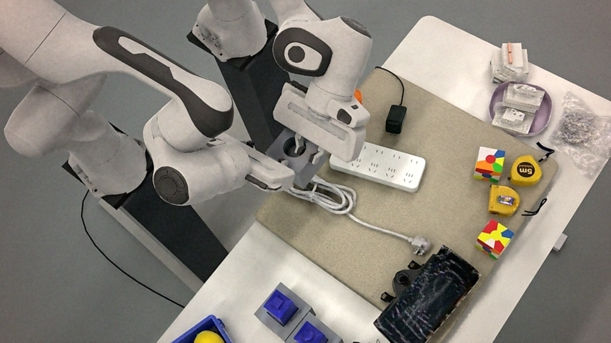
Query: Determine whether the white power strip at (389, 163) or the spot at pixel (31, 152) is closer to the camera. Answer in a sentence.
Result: Of the white power strip at (389, 163) and the spot at pixel (31, 152), the shallower in depth is the spot at pixel (31, 152).
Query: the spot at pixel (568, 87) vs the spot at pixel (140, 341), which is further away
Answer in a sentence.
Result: Given the spot at pixel (568, 87) and the spot at pixel (140, 341), the farther one from the lens is the spot at pixel (140, 341).
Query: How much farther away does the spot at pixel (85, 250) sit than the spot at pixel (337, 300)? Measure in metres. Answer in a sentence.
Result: The spot at pixel (85, 250) sits deeper in the scene than the spot at pixel (337, 300), by 0.98 m.
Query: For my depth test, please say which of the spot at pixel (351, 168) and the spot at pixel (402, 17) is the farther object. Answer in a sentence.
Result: Seen from the camera, of the spot at pixel (351, 168) and the spot at pixel (402, 17) the further one is the spot at pixel (402, 17).
